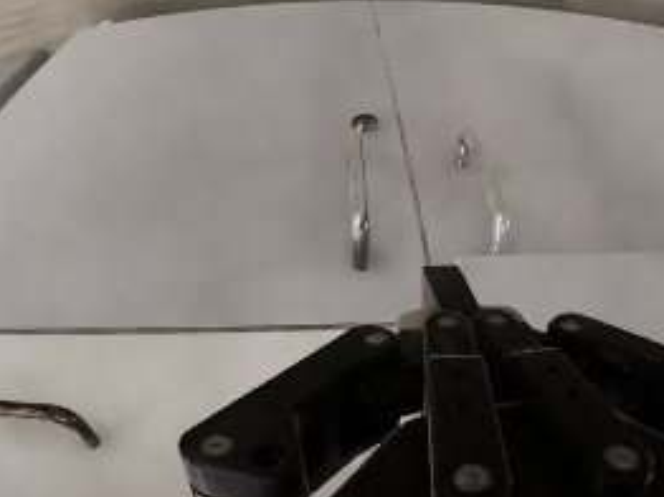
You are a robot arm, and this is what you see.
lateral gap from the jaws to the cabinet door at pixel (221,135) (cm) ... left 13
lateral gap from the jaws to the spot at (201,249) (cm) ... left 12
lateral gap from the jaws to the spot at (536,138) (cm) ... right 13
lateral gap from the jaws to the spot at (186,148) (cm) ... left 16
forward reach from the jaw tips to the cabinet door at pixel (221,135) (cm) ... 27
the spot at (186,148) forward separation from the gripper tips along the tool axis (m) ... 0.25
